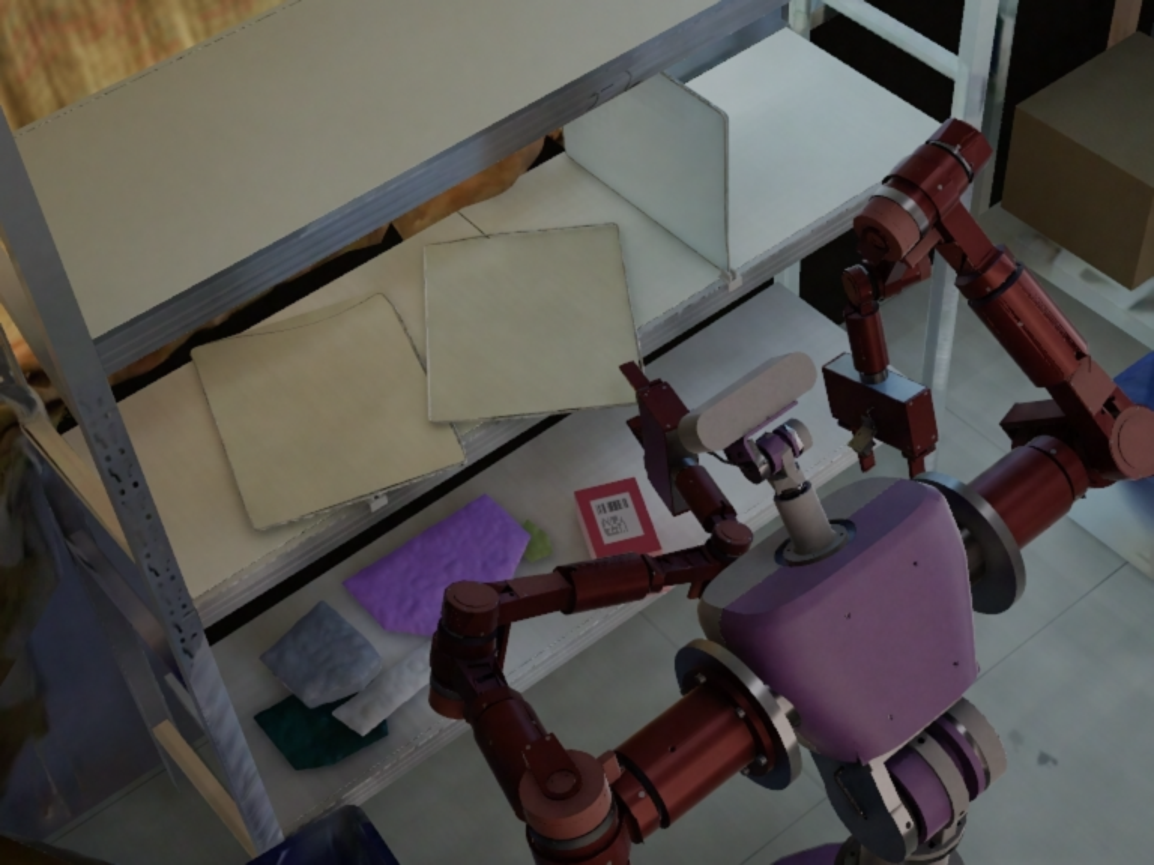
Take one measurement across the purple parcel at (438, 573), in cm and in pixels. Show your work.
True size ≈ 29.4 cm
Endpoints: (374, 617), (515, 522)
Size in the image = sqrt((515 - 374)^2 + (617 - 522)^2) = 170 px
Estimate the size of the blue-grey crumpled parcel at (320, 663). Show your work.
True size ≈ 14.7 cm
Endpoints: (292, 692), (355, 629)
Size in the image = sqrt((355 - 292)^2 + (692 - 629)^2) = 89 px
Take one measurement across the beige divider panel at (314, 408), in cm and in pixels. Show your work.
True size ≈ 29.6 cm
Endpoints: (221, 440), (423, 372)
Size in the image = sqrt((423 - 221)^2 + (440 - 372)^2) = 213 px
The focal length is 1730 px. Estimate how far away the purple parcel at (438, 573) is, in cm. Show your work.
Distance from the camera = focal length * true size / size in the image = 1730 * 29.4 / 170 = 299.2 cm
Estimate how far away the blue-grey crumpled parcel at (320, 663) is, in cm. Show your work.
Distance from the camera = focal length * true size / size in the image = 1730 * 14.7 / 89 = 285.7 cm
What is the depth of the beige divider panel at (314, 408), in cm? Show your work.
Distance from the camera = focal length * true size / size in the image = 1730 * 29.6 / 213 = 240.4 cm
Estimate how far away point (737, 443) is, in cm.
174.4
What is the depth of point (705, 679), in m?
1.748
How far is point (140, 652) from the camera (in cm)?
280.5
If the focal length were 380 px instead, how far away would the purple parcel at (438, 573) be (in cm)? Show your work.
Distance from the camera = focal length * true size / size in the image = 380 * 29.4 / 170 = 65.7 cm
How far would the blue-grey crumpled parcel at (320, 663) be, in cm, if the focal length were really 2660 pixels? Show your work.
Distance from the camera = focal length * true size / size in the image = 2660 * 14.7 / 89 = 439.3 cm
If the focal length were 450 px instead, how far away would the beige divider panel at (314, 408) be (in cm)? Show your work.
Distance from the camera = focal length * true size / size in the image = 450 * 29.6 / 213 = 62.5 cm
